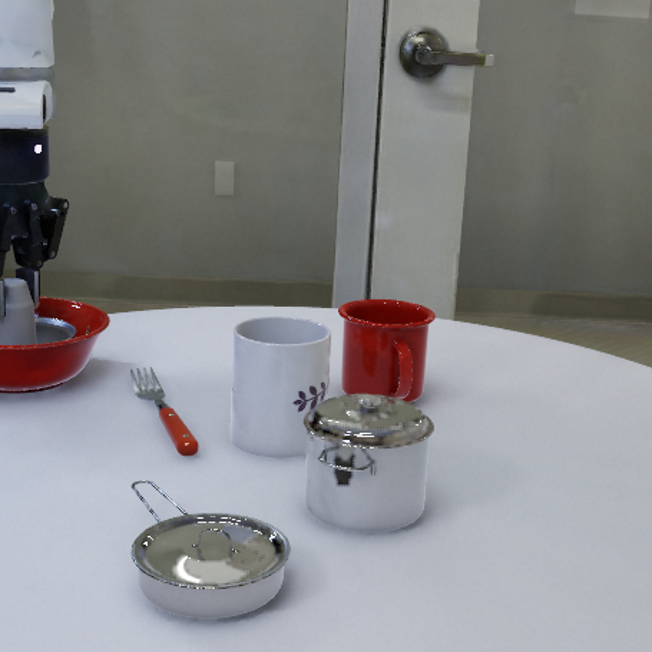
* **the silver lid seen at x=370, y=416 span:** 92 mm
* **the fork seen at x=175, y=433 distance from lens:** 944 mm
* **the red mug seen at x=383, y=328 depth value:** 1047 mm
